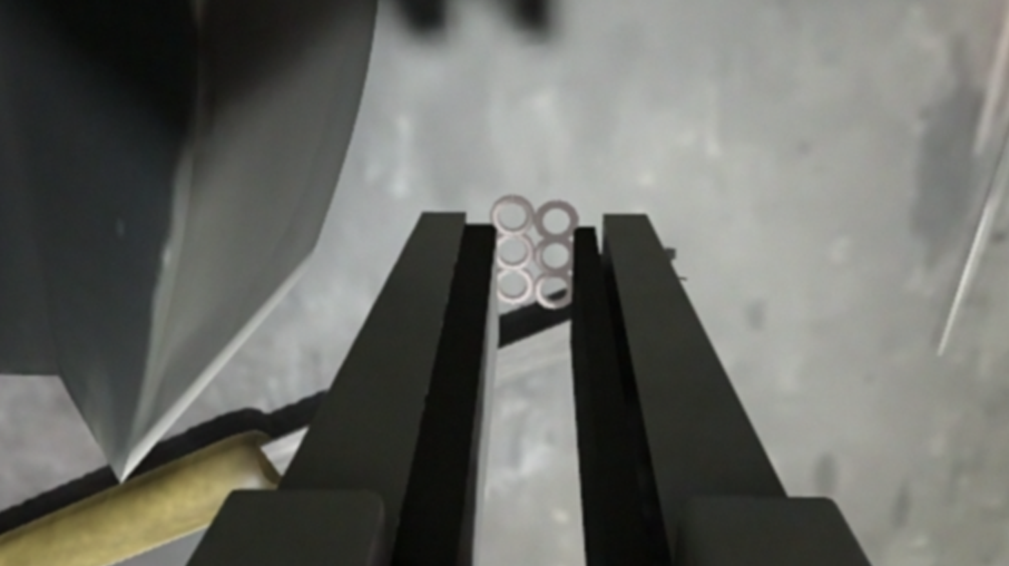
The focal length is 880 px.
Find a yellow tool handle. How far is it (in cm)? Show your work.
Position in the image: (46, 565)
Edge pixels: (86, 499), (114, 563)
Size in the image = sqrt((114 - 86)**2 + (563 - 499)**2) = 70 px
True size ~ 1.2 cm
Distance from the camera = focal length * true size / size in the image = 880 * 1.2 / 70 = 15.1 cm
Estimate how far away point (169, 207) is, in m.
0.085
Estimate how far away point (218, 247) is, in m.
0.094
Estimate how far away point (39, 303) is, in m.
0.125
